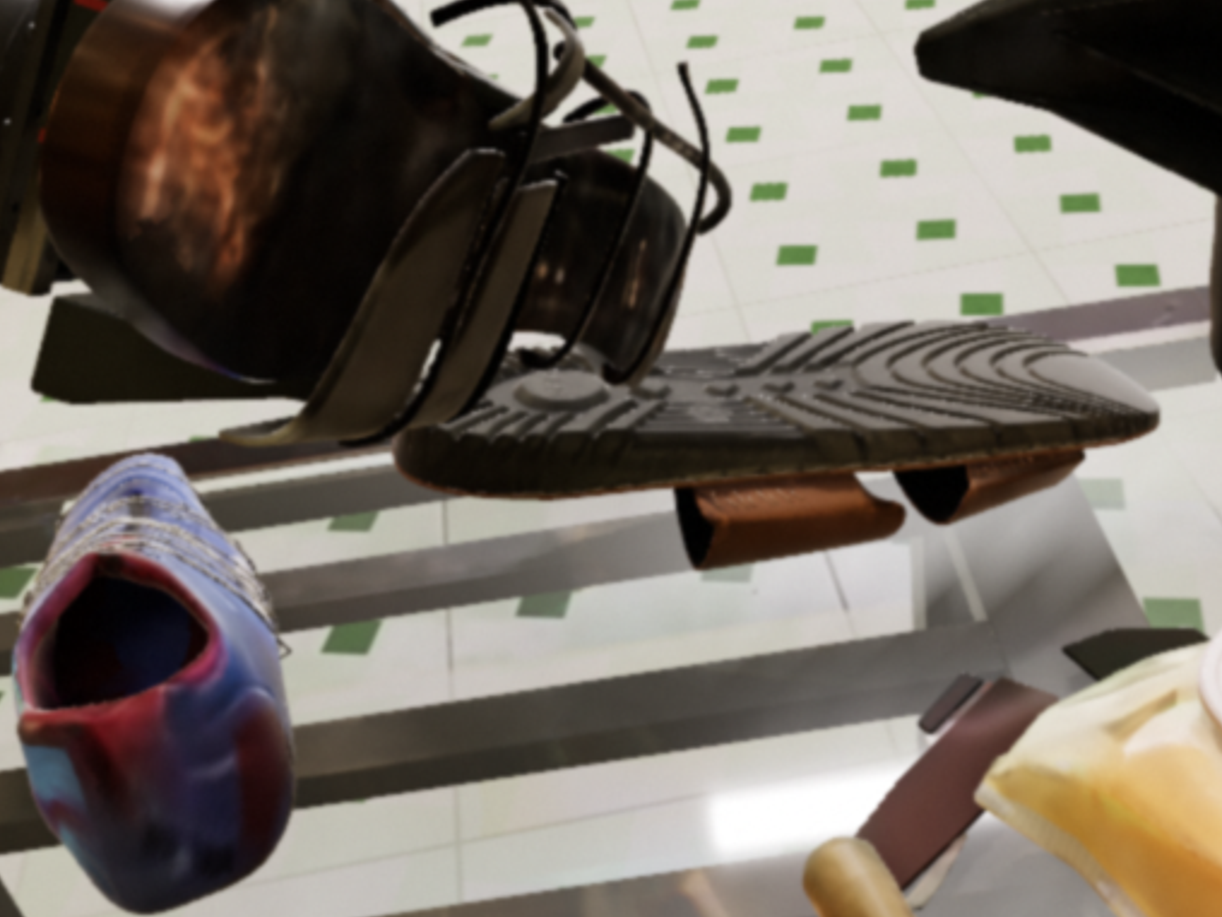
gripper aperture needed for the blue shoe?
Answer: roughly 0.083 m
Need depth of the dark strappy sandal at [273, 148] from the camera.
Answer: 0.240 m from the camera.
